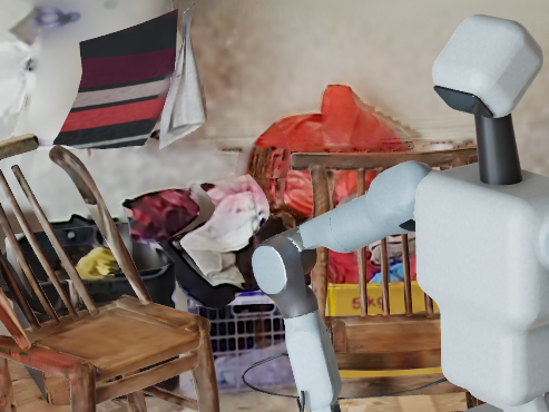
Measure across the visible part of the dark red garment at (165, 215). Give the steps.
Actual span ~ 17.7 cm
Edge pixels: (128, 225), (199, 208)
Apparent span = sqrt((199 - 128)**2 + (225 - 208)**2) = 73 px
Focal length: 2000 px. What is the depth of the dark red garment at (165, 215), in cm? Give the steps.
Distance = focal length * actual span / apparent span = 2000 * 17.7 / 73 = 484.9 cm
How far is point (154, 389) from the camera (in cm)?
436.7
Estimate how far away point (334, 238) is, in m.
3.694
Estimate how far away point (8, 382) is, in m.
4.174
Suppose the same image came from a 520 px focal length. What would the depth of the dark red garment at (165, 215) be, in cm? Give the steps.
Distance = focal length * actual span / apparent span = 520 * 17.7 / 73 = 126.1 cm
